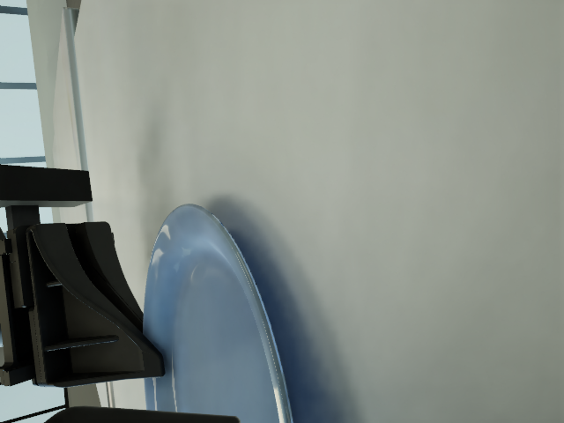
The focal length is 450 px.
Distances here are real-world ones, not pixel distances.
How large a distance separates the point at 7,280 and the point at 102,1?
0.963 ft

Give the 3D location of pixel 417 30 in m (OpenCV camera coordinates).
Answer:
(0.026, -0.035, 0.088)

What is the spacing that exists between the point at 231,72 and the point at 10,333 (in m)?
0.220

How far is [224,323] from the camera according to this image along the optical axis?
192 millimetres

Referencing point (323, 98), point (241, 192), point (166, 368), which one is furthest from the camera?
point (166, 368)

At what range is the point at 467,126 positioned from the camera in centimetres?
8.0

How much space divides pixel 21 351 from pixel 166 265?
13.0 centimetres

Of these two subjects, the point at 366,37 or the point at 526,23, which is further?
the point at 366,37

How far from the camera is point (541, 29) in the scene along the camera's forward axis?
6.7 centimetres

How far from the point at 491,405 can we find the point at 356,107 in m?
0.069

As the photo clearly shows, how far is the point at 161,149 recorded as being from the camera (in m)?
0.287

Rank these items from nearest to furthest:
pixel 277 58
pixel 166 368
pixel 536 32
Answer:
pixel 536 32, pixel 277 58, pixel 166 368

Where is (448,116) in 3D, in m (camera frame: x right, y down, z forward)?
(0.031, -0.018, 0.084)

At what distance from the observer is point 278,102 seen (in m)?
0.142

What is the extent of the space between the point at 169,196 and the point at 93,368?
0.115 m

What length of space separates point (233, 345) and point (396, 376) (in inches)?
3.66

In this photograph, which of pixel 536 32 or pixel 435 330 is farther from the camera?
pixel 435 330

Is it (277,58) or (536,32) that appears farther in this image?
(277,58)

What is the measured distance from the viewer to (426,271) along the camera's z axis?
93mm

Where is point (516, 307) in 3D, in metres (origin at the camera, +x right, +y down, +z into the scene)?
(0.039, 0.016, 0.075)

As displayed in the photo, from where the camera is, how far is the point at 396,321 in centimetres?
10.3

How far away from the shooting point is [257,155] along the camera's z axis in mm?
160

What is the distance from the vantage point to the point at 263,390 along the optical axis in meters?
0.161
